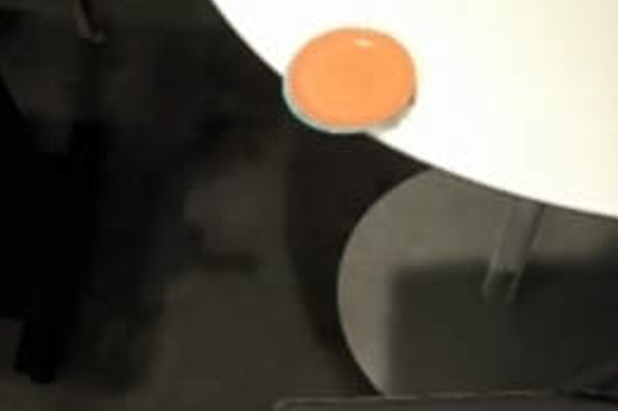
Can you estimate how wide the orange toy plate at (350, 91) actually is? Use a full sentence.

The real width of the orange toy plate at (350, 91) is roughly 9.7 cm.

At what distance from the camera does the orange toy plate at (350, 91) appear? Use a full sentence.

The estimated depth of the orange toy plate at (350, 91) from the camera is 69.6 cm.

